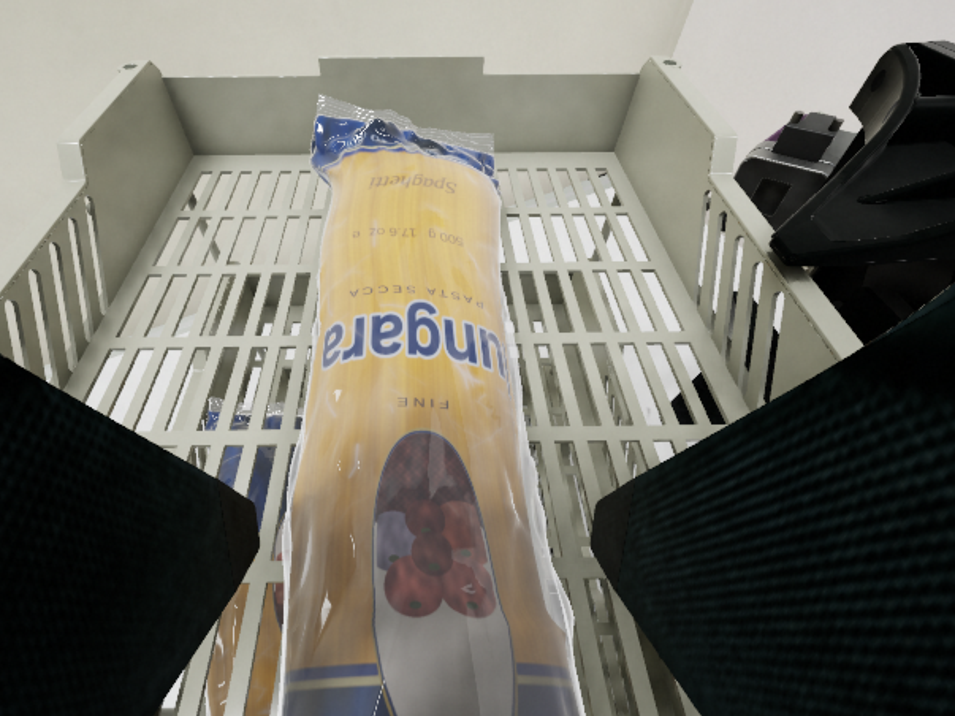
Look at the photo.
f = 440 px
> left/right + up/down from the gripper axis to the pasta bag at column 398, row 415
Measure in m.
In the gripper's own frame, pointing the fingers straight at the pasta bag at column 398, row 415 calls for a shift of 0.005m left and 0.014m up.
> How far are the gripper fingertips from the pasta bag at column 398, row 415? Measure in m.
Distance from the claw tips to the pasta bag at column 398, row 415 is estimated at 0.017m.
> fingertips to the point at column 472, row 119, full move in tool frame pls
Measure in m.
The fingertips will meet the point at column 472, row 119 after a gripper-frame move of 0.026m right, 0.118m up and 0.170m forward.
